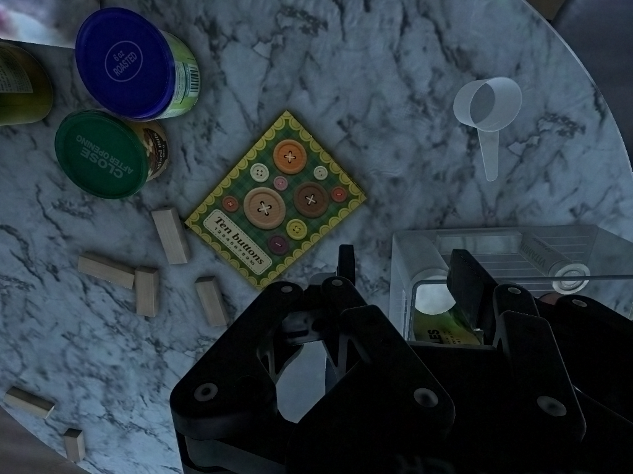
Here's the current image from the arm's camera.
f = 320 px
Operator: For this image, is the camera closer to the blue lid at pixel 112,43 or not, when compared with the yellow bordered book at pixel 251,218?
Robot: Yes.
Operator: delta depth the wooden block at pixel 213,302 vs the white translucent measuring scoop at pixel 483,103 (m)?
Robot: ~0.106 m.
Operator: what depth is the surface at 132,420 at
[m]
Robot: ~0.582 m.
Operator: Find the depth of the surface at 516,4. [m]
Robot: ~0.305 m.
